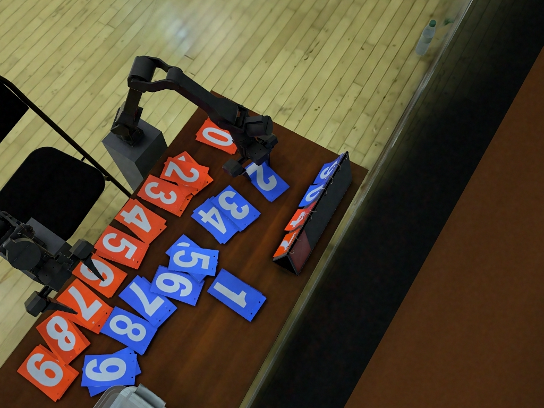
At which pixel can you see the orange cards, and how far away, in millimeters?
(52, 332), 1315 millimeters

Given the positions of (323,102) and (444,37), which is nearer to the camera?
(323,102)

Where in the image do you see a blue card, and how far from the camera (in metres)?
[209, 218], 1.449 metres

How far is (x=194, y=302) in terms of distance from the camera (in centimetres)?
134.9

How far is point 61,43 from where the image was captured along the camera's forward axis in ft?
8.660

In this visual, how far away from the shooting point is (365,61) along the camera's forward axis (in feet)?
8.582

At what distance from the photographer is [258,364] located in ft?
4.246

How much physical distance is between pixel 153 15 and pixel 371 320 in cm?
206.0

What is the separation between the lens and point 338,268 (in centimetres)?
216.1

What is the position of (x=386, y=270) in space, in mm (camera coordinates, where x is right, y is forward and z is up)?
(524, 2159, -305)

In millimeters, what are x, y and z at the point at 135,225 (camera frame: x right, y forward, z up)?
(-415, 1436, -65)

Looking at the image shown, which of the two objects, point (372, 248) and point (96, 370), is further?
point (372, 248)

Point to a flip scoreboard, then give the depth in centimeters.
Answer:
[327,200], 136.9 centimeters

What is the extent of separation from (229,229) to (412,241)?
3.646 ft

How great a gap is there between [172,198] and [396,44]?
1.792m

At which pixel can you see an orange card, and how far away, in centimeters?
[131,211], 145.4 centimeters

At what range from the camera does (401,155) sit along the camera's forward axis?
2.389 metres

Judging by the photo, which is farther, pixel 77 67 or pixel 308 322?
pixel 77 67

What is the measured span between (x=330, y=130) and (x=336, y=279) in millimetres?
782

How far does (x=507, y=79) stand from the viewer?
257.6 centimetres

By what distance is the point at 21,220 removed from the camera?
1.853m

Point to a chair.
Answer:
(60, 180)
